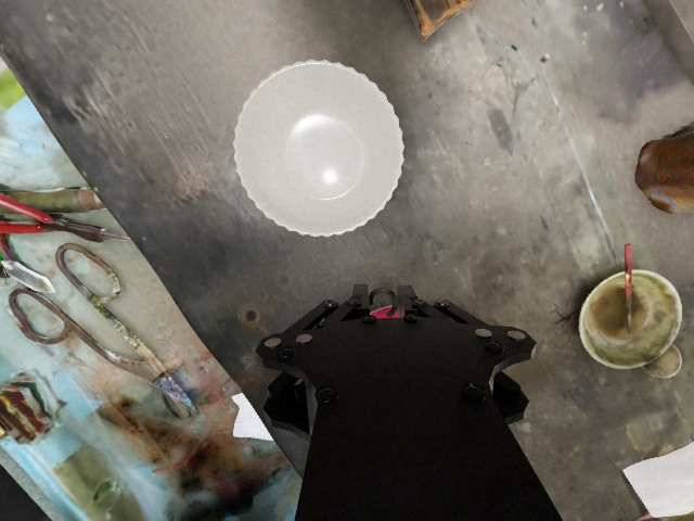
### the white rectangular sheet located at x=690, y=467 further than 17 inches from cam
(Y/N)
N

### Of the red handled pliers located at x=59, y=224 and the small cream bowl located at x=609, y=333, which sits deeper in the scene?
The red handled pliers

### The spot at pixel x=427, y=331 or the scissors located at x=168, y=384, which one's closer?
The spot at pixel x=427, y=331

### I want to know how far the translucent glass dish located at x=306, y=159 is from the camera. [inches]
7.7 inches

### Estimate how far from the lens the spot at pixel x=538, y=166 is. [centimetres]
20.0 centimetres

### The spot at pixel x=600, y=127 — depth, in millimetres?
195 millimetres

